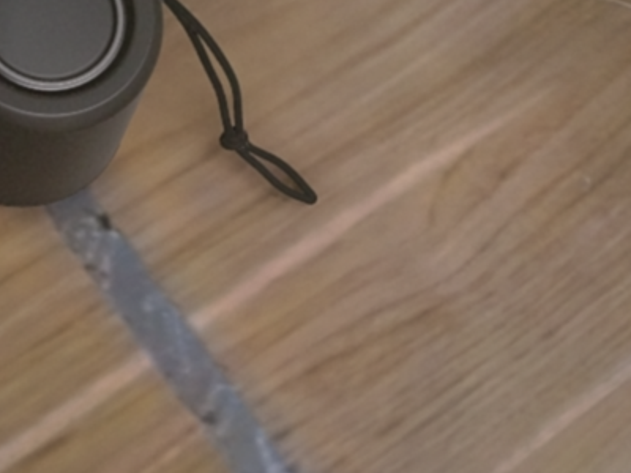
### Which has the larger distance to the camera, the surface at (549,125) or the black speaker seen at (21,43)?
The surface at (549,125).

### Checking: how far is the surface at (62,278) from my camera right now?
Approximately 1.005 m.

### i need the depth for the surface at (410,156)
Approximately 1.045 m.

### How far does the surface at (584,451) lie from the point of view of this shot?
Approximately 1.029 m.

